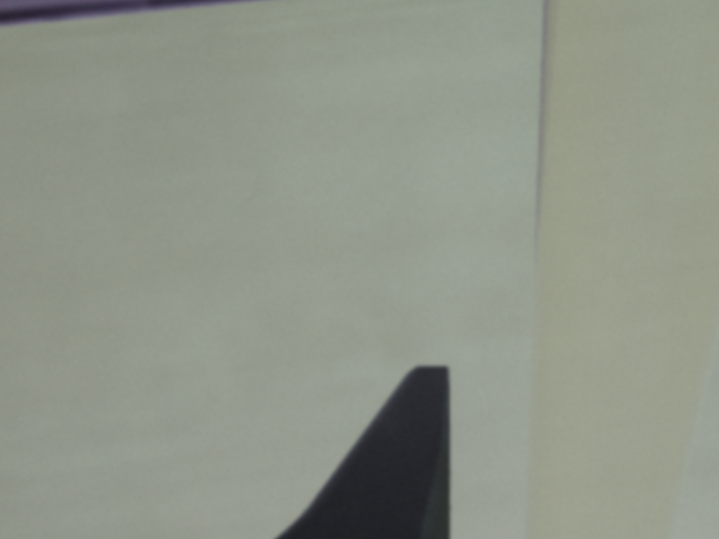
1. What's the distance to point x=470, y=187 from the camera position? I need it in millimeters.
349 mm
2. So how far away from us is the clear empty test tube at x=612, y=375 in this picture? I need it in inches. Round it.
5 in
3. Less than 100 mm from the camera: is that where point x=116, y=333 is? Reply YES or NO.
NO
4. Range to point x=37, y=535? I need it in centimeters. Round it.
31 cm
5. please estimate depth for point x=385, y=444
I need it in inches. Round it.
4 in
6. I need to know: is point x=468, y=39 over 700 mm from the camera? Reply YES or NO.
NO
